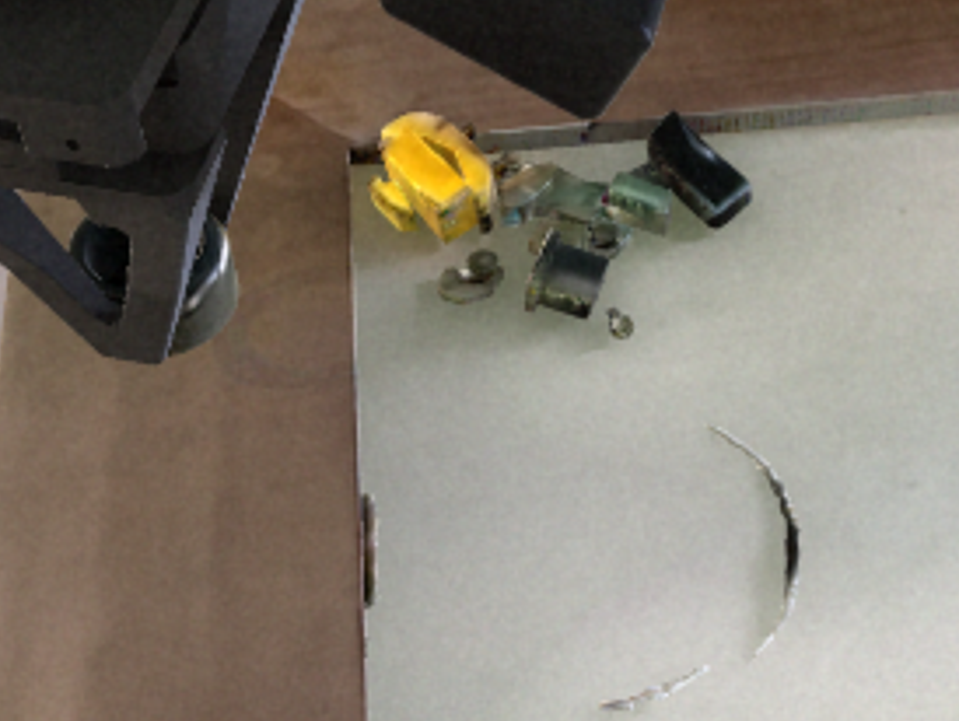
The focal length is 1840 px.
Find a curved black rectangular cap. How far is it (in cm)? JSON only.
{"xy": [722, 194], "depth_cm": 47.1}
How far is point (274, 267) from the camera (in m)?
0.464
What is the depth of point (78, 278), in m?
0.370
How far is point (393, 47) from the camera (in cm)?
51.1
